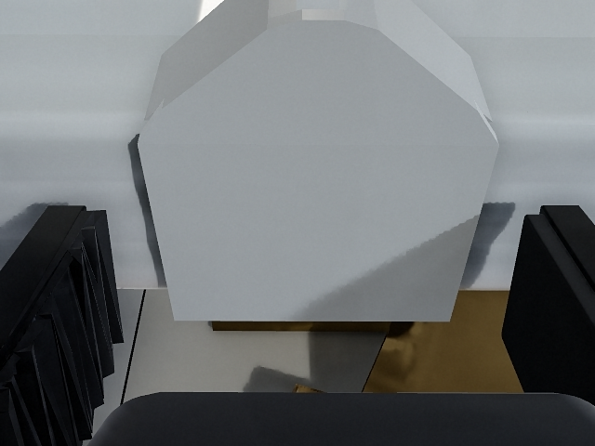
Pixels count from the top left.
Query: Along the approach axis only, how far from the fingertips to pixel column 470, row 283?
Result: approximately 2 cm
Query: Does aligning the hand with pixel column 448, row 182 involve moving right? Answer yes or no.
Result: yes
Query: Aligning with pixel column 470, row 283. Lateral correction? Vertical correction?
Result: right 3 cm, down 1 cm
